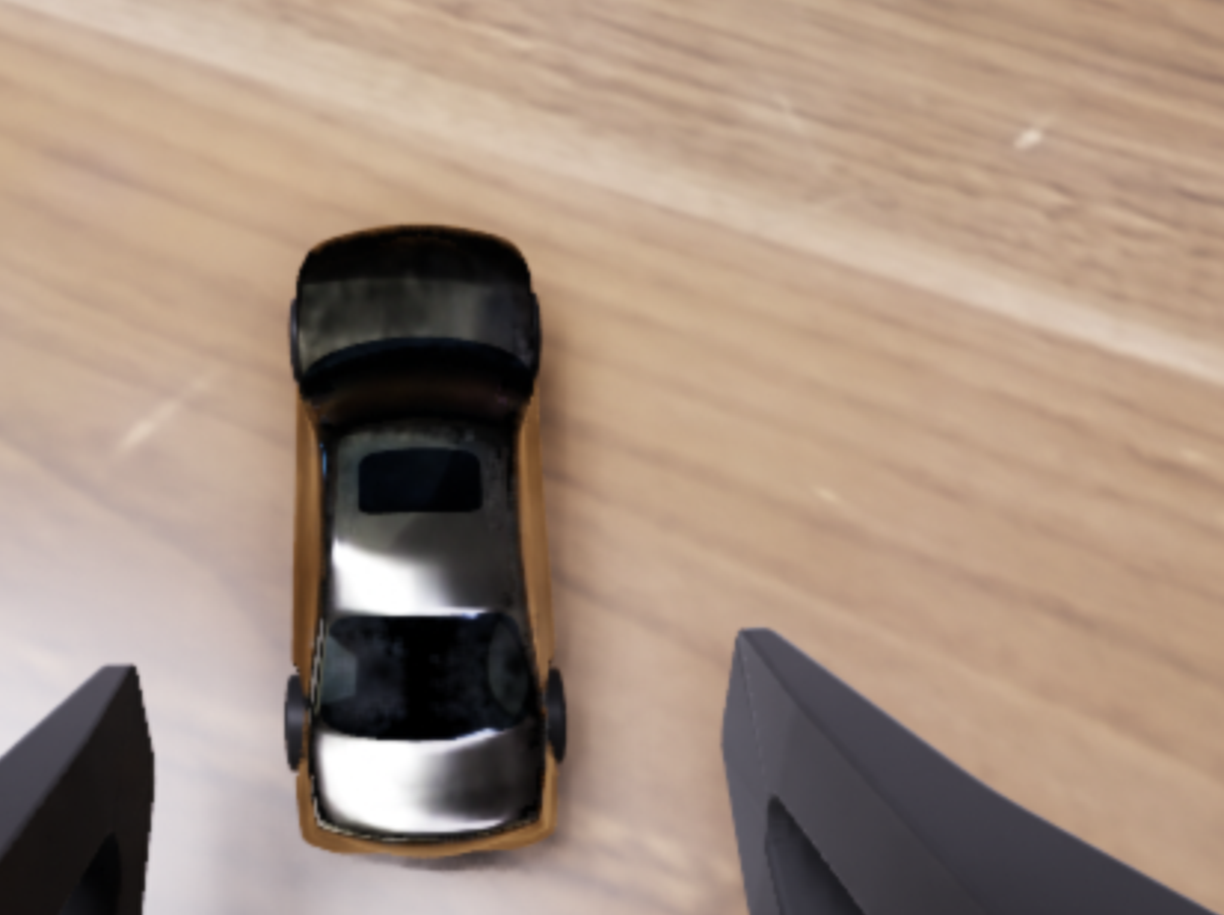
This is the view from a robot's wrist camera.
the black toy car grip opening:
1.1 inches
